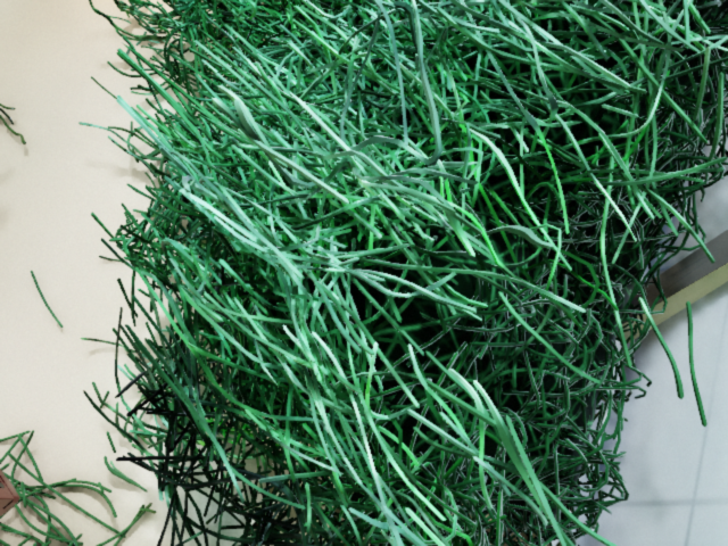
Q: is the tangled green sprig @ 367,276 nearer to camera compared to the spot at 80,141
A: yes
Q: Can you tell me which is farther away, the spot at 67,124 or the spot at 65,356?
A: Farther: the spot at 67,124
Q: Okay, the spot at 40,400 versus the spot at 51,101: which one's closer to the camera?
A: The spot at 40,400, I think.
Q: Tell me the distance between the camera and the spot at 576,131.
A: 303 mm.
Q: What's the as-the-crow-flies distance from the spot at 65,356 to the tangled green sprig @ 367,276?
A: 298 mm
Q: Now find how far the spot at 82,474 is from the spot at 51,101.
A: It comes to 304 mm.
